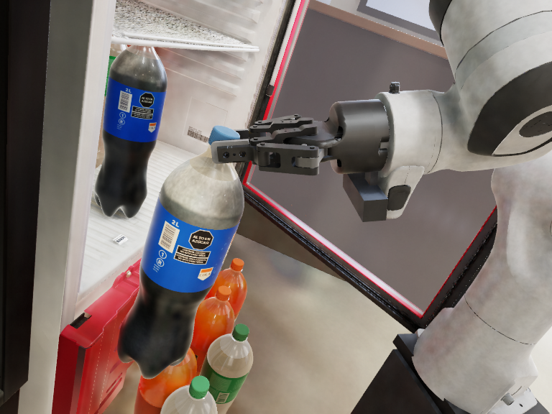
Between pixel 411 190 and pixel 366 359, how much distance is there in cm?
102.5

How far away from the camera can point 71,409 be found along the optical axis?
0.581m

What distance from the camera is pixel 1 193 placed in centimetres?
30.2

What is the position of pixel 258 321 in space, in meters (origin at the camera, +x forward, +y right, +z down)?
(1.236, -0.059, 0.383)

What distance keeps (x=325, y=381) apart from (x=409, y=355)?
55.9 cm

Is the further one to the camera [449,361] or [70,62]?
[449,361]

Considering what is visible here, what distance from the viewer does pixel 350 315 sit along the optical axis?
1.426 m

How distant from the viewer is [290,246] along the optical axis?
5.349 ft

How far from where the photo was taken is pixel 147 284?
1.373ft

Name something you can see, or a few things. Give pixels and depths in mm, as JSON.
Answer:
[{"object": "white wire shelf", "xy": [166, 26], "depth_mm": 649}, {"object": "large cola bottle", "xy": [134, 116], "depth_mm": 613}]

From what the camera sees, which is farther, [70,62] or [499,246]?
[499,246]

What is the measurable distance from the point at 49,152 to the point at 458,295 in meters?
0.692

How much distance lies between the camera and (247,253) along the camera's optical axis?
1567mm

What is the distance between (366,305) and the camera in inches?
59.97

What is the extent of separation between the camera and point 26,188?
320 mm

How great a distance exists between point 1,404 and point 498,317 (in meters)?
0.627

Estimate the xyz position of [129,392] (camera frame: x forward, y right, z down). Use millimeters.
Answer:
(888, -353, 445)

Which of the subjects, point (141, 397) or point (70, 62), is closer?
point (70, 62)
